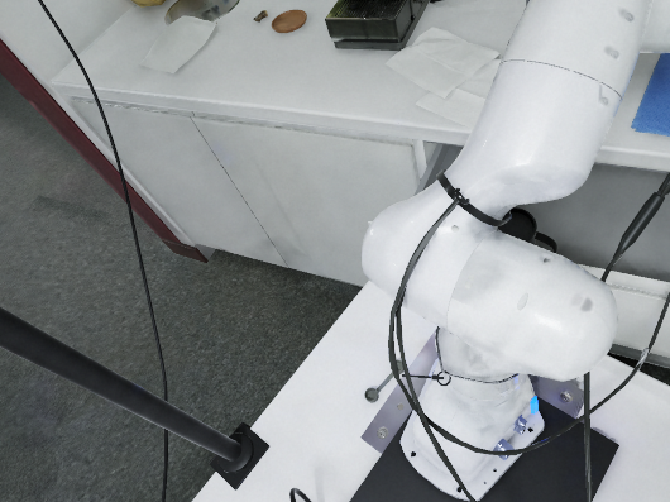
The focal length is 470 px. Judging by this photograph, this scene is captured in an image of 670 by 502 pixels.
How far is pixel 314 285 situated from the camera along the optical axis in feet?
6.076

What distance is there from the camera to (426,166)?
1.014 metres

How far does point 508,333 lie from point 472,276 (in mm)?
56

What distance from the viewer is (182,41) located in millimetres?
1299

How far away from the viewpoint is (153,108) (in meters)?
1.301

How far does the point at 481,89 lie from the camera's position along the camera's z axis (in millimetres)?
889

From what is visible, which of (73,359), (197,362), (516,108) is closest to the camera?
(516,108)

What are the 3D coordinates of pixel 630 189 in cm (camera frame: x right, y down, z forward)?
(60.7, -12.6, 90.2)

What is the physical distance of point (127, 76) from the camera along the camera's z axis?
130.0cm

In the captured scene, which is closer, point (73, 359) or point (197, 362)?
point (73, 359)

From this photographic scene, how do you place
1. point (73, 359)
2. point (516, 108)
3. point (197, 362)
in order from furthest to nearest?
point (197, 362) → point (73, 359) → point (516, 108)

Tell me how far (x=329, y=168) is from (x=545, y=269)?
2.696ft

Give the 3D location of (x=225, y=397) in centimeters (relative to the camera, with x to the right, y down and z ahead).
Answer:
(-37.3, 51.9, 168.1)

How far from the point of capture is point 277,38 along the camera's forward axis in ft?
3.990

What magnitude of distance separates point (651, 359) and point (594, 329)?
112.7 cm

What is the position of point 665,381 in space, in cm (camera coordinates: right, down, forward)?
(98.8, 38.9, 129.3)

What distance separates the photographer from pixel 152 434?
168.1cm

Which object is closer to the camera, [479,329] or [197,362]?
[479,329]

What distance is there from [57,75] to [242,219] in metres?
0.639

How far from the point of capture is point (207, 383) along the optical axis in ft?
5.687

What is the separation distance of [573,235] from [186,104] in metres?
0.935

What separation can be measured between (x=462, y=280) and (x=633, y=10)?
0.249m
